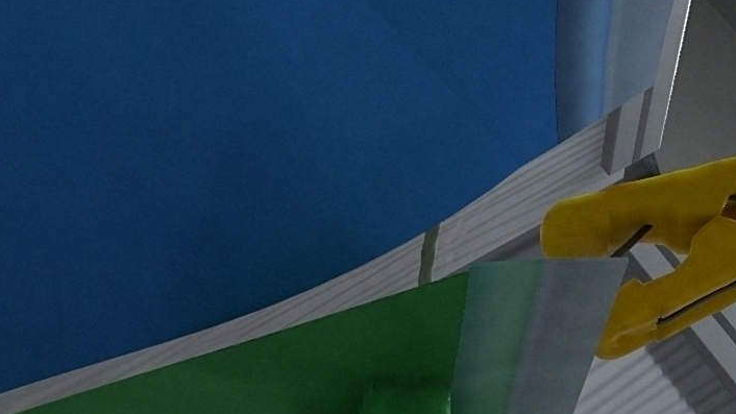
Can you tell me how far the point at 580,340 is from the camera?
0.443 ft

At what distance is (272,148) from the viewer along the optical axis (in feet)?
0.420

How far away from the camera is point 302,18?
121mm

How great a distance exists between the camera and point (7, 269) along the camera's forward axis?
126 millimetres

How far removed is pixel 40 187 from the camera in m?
0.120

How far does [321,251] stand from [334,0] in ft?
0.088

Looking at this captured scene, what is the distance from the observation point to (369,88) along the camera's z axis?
0.425ft

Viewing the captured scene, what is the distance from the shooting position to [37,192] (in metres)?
0.121

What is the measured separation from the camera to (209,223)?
0.428ft

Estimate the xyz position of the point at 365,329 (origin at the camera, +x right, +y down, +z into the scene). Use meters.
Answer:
(0.000, 0.011, 0.131)

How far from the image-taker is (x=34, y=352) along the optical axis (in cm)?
13.5

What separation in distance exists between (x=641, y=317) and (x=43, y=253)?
120 millimetres

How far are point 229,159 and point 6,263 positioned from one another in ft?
0.067

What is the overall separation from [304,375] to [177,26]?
0.041m

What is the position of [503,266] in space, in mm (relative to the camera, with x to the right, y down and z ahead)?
(11, 5, 120)

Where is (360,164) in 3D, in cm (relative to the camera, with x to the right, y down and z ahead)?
(-0.1, -0.4, 13.4)

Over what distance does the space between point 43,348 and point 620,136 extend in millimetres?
765

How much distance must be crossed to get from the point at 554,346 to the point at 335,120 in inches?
1.14
